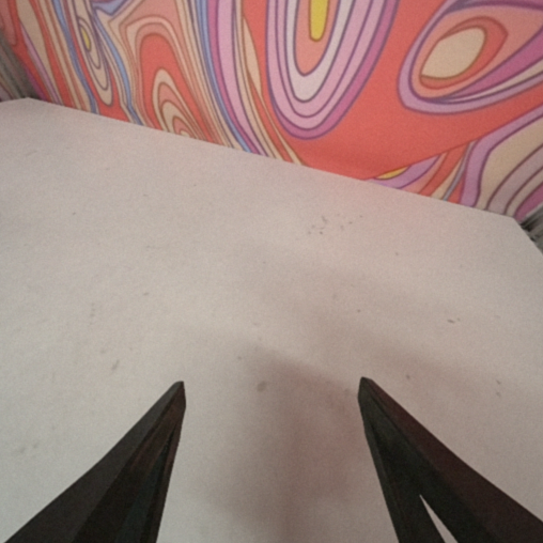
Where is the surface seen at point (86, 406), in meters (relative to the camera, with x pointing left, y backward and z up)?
(0.124, -0.140, -0.086)

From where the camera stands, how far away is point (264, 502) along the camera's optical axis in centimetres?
13.0

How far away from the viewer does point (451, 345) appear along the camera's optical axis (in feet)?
0.668

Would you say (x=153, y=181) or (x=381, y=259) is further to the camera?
(x=153, y=181)

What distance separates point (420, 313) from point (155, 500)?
0.239 meters

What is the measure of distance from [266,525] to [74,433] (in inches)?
4.91

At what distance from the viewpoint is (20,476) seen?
0.120 metres

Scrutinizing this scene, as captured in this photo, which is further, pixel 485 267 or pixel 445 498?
pixel 485 267

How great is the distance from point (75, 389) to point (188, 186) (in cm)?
26.9

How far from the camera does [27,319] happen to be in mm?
165

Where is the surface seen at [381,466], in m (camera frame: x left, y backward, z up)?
(-0.036, -0.079, -0.064)

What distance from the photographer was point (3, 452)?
12.3cm

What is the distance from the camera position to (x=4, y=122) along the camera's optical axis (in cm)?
36.2

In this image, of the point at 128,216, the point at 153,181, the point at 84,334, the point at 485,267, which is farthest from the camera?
the point at 153,181

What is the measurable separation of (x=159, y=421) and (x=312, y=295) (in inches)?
6.59

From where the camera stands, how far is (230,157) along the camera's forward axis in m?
0.377

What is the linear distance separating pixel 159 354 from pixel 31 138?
19.96 inches

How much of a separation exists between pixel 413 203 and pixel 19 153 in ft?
2.172

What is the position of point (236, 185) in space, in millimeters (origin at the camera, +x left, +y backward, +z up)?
(59, -321, 146)

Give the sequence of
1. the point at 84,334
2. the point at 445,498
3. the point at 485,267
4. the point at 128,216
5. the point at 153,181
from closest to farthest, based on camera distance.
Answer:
the point at 445,498 → the point at 84,334 → the point at 128,216 → the point at 485,267 → the point at 153,181

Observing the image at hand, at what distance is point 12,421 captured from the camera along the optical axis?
131 millimetres

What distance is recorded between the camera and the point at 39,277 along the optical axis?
186 mm

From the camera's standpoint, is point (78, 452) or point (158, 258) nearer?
point (78, 452)
